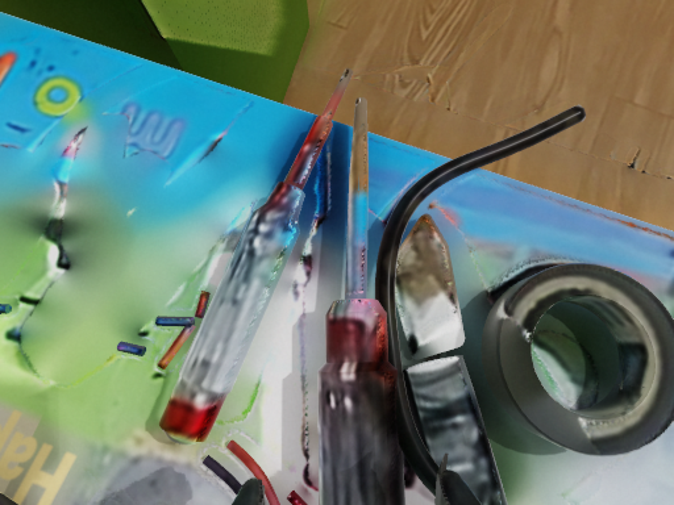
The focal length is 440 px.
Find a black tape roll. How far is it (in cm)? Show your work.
Position in the image: (608, 291)
Edges: (577, 263), (577, 452)
Apparent size = 452 - 263 = 189 px
Actual size ~ 5.3 cm
Depth = focal length * actual size / apparent size = 440 * 5.3 / 189 = 12.3 cm
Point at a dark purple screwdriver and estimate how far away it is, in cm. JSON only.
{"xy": [354, 441], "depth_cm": 11.5}
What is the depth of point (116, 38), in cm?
26.4
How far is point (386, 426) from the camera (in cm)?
11.7
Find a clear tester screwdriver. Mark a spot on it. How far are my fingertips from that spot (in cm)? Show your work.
Where the fingertips would meet: at (351, 493), depth ~ 9.4 cm
Clear tester screwdriver: at (248, 284), depth ~ 13.2 cm
Ahead = object depth - fingertip depth = 13.2 - 9.4 = 3.8 cm
Right of the fingertips ~ -3.0 cm
Down from the fingertips ~ -4.2 cm
Total distance = sqrt(ahead**2 + right**2 + down**2) = sqrt(3.8**2 + (-3.0)**2 + (-4.2)**2) = 6.4 cm
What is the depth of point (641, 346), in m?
0.130
